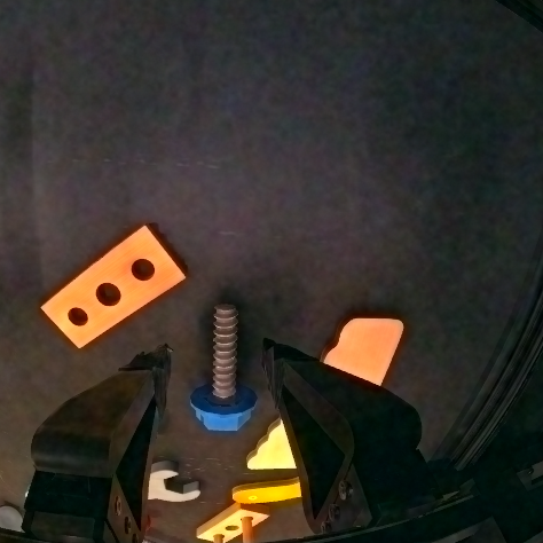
Question: distance camera the blue-headed bolt near (220, 406)
Give it in mm. Answer in a sentence.
Answer: The camera sees the blue-headed bolt near (220, 406) at a depth of 157 mm.

Question: How far is the blue-headed bolt near (220, 406) to the short strip near (86, 281) (mm)? Answer in a sentence.
Answer: The segment joining the blue-headed bolt near (220, 406) and the short strip near (86, 281) has a length of 87 mm.

Question: What's the camera's distance to the short strip near (86, 281) (mm)? Answer in a sentence.
Answer: The distance from the camera to the short strip near (86, 281) is 142 mm.

Question: Looking at this photo, would you say the spot at (225, 115) is nearer to the camera than the spot at (53, 328)? Answer yes or no.
Answer: Yes.

Question: What distance is the spot at (238, 276) from the camera at (mm)? Answer in a sentence.
Answer: The distance between the lens and the spot at (238, 276) is 159 mm.

Question: How far is the spot at (361, 144) from where the picture was taken (mm)? Answer in a sentence.
Answer: The distance from the camera to the spot at (361, 144) is 145 mm.

Question: Depth reading at the spot at (469, 5) (mm)? Answer in a sentence.
Answer: From the lens, the spot at (469, 5) is about 122 mm away.

